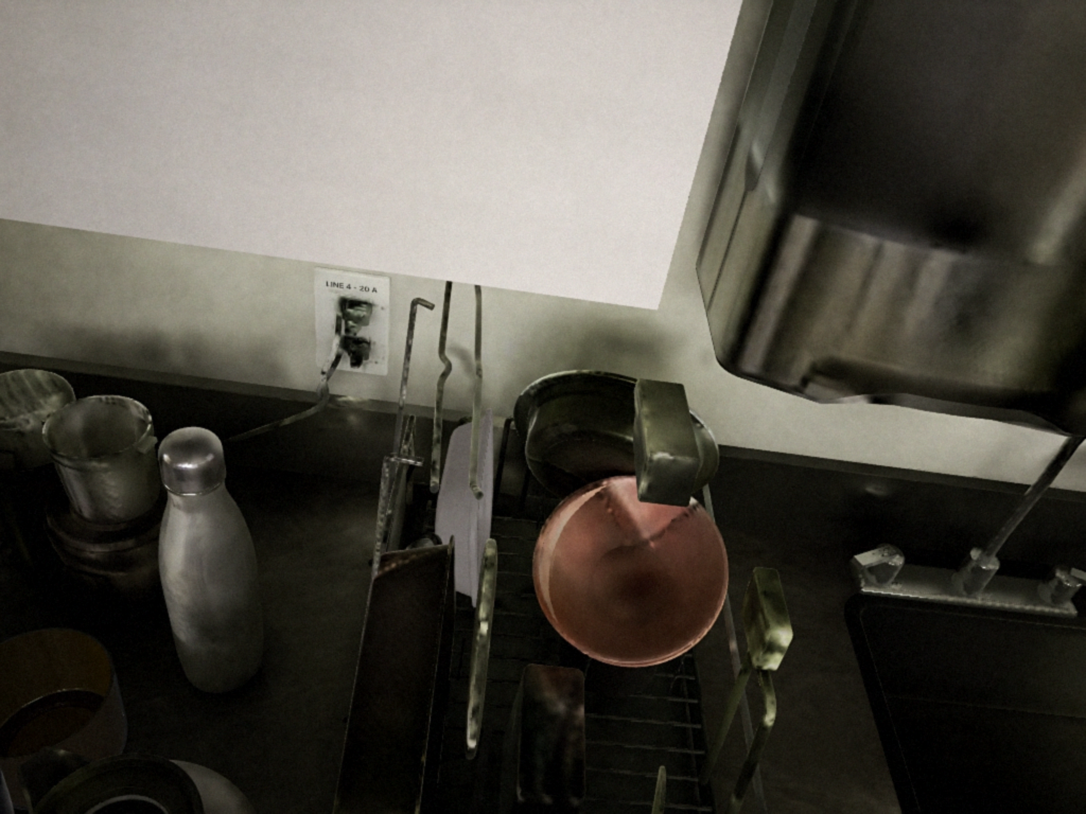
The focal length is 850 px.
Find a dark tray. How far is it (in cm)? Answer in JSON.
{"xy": [402, 728], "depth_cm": 48.7}
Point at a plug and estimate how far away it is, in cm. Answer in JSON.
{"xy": [361, 318], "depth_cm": 79.0}
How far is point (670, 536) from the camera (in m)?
0.705
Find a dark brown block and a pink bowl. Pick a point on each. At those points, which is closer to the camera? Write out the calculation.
Dark brown block: pixel (538, 729), depth ≈ 57.5 cm
Pink bowl: pixel (618, 579), depth ≈ 70.5 cm
Depths: 57.5 < 70.5
Closer to the camera: dark brown block
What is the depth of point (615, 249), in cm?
41.0
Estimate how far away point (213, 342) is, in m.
0.848
